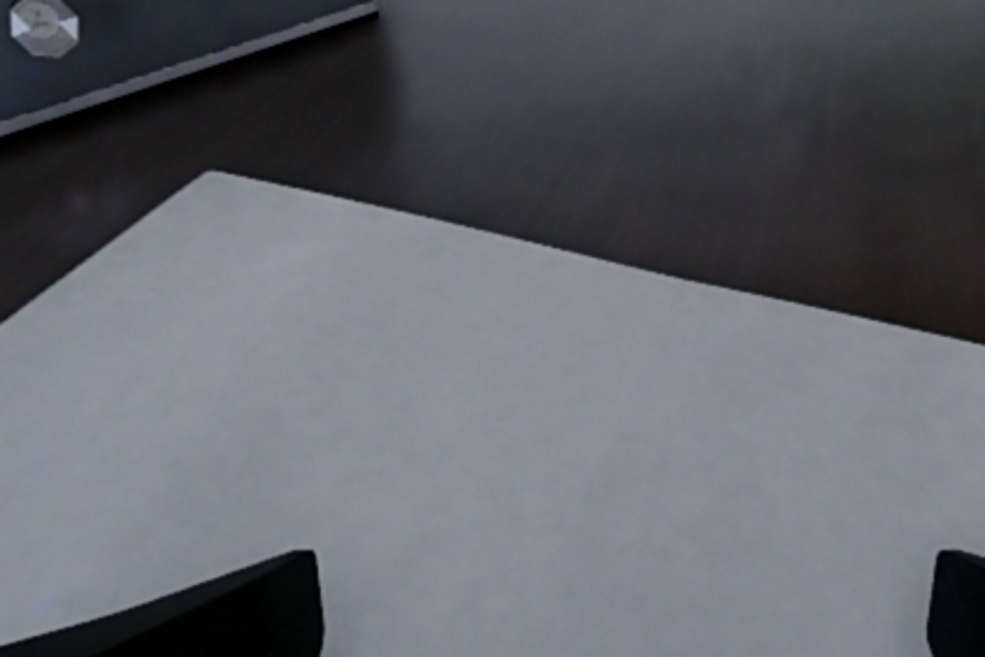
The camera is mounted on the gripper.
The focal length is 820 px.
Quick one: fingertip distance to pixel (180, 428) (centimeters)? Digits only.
10.9
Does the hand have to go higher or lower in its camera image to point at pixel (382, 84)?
up
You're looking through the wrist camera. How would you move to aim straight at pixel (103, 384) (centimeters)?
11.2 to the left / 0.3 up
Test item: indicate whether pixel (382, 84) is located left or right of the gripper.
left
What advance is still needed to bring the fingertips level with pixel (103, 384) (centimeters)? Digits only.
7.3
